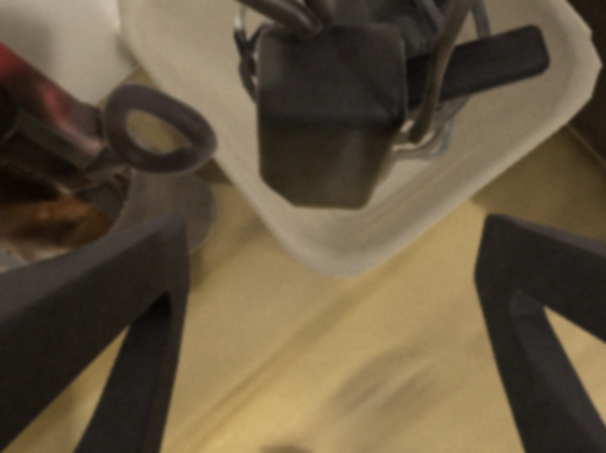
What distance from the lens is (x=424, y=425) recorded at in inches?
10.49

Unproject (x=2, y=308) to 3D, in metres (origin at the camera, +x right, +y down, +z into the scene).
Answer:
(-0.023, 0.006, 0.039)

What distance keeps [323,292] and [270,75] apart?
0.155m

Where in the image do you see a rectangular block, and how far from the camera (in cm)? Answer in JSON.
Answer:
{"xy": [348, 119], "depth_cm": 13.6}

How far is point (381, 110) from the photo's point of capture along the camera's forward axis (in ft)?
0.441

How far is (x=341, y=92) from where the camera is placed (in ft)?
0.447

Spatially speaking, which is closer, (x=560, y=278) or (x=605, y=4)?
(x=560, y=278)

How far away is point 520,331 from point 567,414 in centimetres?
1.3

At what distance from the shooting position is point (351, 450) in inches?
10.66

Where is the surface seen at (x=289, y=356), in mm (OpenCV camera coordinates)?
(-7, 69, 275)

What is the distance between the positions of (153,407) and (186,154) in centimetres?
9.5

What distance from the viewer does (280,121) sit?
0.459ft

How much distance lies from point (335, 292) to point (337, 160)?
130 mm

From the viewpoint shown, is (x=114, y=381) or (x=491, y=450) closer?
(x=114, y=381)

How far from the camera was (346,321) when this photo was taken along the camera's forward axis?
272 millimetres

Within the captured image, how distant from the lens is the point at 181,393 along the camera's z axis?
282 mm

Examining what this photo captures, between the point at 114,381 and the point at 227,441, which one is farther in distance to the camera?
the point at 227,441

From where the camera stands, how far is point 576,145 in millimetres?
258
